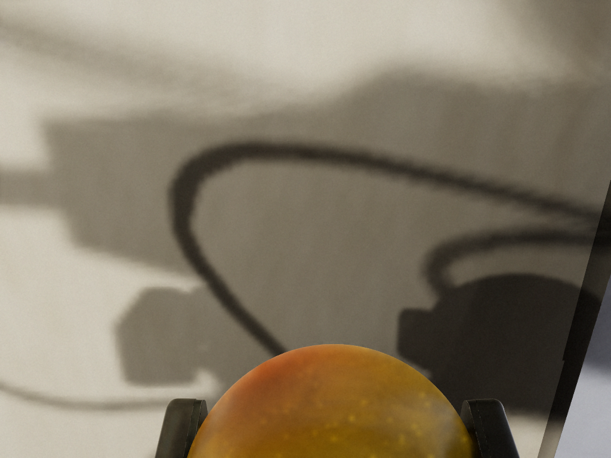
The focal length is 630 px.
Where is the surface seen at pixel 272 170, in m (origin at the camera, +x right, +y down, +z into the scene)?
(-0.009, -0.017, 0.177)

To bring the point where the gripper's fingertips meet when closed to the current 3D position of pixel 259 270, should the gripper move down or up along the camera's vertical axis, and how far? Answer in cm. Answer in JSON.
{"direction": "up", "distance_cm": 2.6}

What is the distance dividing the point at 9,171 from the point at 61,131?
0.84 inches

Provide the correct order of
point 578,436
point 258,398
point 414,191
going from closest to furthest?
point 258,398, point 414,191, point 578,436

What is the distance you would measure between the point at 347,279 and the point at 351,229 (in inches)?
0.74

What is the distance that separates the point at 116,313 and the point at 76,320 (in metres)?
0.014

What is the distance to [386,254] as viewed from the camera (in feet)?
0.631

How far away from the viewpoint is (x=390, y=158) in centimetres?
17.4

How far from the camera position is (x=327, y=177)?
7.00 inches

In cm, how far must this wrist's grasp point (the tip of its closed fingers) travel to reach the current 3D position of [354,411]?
3.6

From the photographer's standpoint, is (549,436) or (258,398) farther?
(549,436)

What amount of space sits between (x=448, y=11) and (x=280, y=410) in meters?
0.105

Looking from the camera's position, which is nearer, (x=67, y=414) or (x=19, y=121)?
(x=19, y=121)

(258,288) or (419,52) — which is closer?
(419,52)

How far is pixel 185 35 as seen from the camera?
15.6 centimetres

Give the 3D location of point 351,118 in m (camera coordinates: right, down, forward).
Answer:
(0.012, -0.030, 0.168)

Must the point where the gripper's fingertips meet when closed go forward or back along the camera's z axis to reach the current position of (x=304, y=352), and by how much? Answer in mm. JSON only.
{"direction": "back", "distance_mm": 17}

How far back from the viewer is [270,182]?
0.179 m

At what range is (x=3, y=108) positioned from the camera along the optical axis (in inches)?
6.61

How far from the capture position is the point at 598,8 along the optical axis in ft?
0.497

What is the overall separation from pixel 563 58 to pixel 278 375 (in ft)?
0.360

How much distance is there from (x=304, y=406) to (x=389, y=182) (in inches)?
3.65

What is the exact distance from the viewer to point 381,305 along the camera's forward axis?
0.203 m

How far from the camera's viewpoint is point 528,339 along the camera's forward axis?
21.0 cm

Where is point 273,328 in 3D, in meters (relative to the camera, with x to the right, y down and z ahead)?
(-0.011, 0.033, 0.210)

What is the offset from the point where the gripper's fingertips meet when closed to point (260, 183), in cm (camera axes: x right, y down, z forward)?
(-1.9, -5.1, 4.7)

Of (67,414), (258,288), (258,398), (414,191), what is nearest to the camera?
(258,398)
